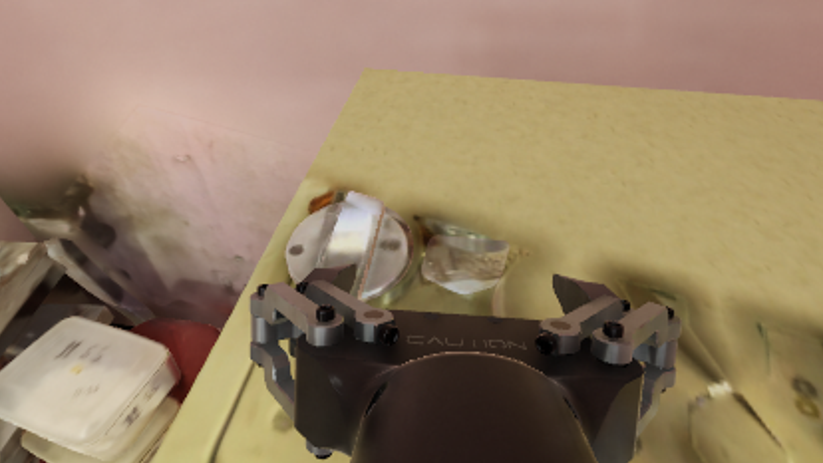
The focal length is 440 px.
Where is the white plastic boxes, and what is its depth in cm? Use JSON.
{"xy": [80, 384], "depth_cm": 73.9}
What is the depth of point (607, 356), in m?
0.11
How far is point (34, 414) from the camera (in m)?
0.70
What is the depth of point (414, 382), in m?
0.08
